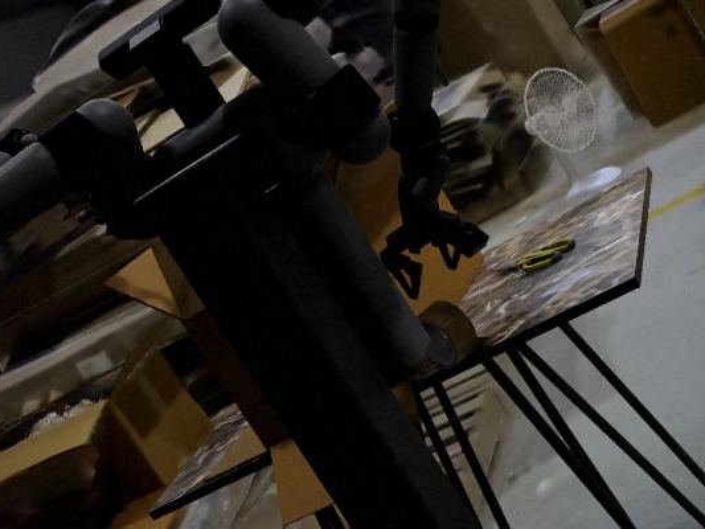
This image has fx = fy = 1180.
Depth estimate for the open cardboard box at <41, 486>, please.
(1) 2.9 metres (2) 5.3 metres
-> 1
From this vantage point, how far off is the point at <251, 446>?
(1) 2.0 metres (2) 3.3 metres
-> 1
the point at <283, 237> or the point at <425, 143> nearer to camera
(1) the point at <283, 237> (2) the point at <425, 143>
-> 1
